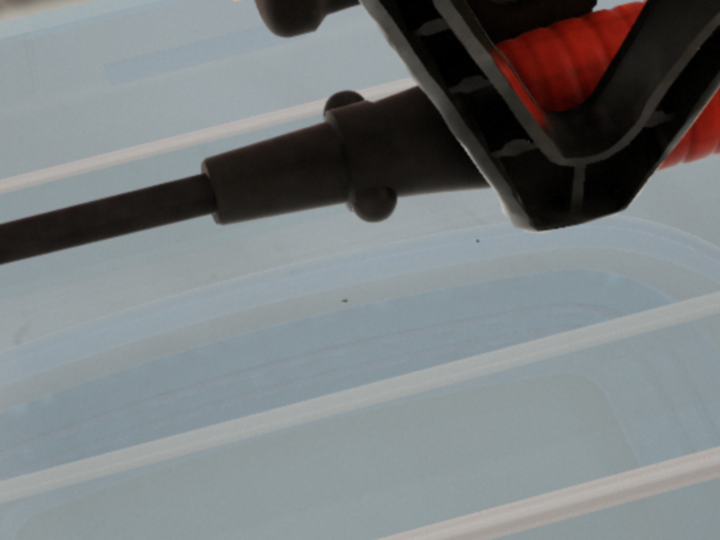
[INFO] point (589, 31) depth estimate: 36.3 centimeters.
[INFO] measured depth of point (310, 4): 41.6 centimeters.
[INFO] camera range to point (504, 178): 35.2 centimeters.
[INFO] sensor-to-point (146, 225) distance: 35.8 centimeters.
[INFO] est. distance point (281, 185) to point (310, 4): 6.3 centimeters.
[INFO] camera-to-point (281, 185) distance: 35.8 centimeters.
